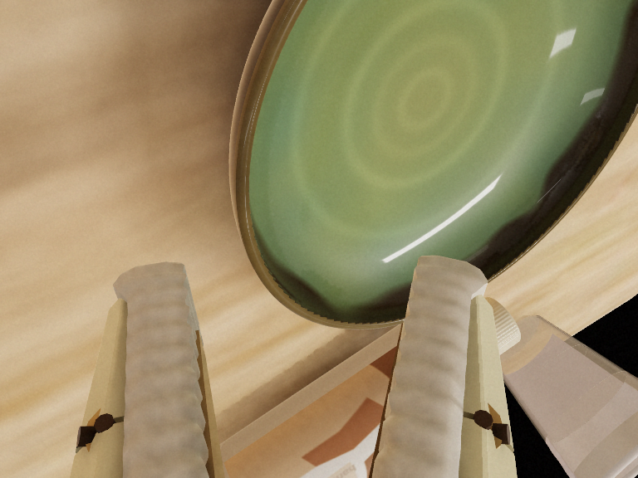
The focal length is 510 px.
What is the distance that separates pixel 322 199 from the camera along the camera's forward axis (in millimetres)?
219

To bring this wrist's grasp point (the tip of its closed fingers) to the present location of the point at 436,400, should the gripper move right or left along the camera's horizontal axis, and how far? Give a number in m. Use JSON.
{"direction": "right", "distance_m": 0.023}

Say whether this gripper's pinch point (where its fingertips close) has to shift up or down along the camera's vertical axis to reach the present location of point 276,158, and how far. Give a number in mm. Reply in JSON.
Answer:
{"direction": "up", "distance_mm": 37}

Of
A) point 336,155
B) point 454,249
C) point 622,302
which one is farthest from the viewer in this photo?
point 622,302

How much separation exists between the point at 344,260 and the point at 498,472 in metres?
0.163

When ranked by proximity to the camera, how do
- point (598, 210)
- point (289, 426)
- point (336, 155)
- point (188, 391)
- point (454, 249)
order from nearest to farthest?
1. point (188, 391)
2. point (336, 155)
3. point (454, 249)
4. point (289, 426)
5. point (598, 210)

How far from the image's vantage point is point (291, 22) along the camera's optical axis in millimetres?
132

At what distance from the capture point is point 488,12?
0.207 metres

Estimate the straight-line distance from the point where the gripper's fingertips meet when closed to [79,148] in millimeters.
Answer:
96

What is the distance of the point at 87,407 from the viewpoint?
96 millimetres

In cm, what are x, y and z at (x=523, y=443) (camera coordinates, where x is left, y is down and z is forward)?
(-37.0, 37.0, 93.0)

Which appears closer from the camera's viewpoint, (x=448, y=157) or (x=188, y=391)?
(x=188, y=391)

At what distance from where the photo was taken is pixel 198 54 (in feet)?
0.570

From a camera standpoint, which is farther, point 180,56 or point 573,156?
point 573,156

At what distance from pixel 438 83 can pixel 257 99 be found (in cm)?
10.9

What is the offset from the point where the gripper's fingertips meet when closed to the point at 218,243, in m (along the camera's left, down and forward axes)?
(0.040, -0.006, 0.098)

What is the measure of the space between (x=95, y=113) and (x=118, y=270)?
6.9cm

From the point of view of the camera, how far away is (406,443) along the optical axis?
0.076 meters

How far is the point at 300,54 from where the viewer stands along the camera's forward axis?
168 millimetres

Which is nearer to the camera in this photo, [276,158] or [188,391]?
[188,391]

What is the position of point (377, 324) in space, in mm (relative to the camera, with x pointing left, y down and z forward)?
(-28, 40, 242)

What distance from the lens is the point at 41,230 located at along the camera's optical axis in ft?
0.602

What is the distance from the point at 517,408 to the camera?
97.6 cm

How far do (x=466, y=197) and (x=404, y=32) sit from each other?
0.334 feet

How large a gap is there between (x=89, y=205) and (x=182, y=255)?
0.047 meters

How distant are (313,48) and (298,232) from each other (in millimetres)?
75

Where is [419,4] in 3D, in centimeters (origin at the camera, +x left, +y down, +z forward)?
(-3.7, -8.6, 18.9)
